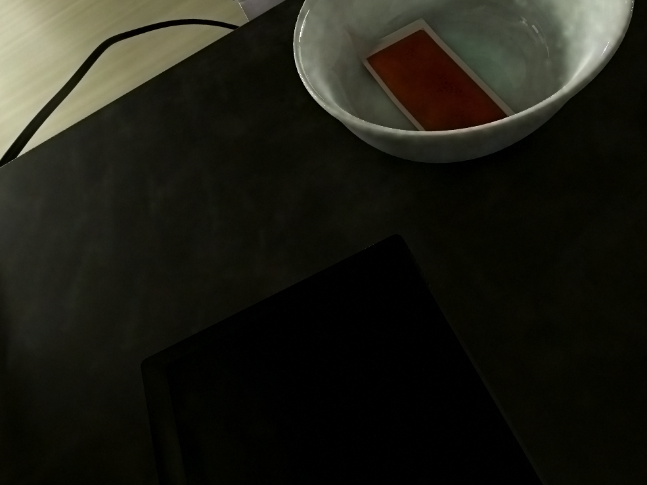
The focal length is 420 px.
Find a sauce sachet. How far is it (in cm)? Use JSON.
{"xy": [455, 104], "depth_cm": 18.4}
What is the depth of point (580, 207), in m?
0.162
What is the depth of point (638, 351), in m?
0.137
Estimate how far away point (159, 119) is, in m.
0.266
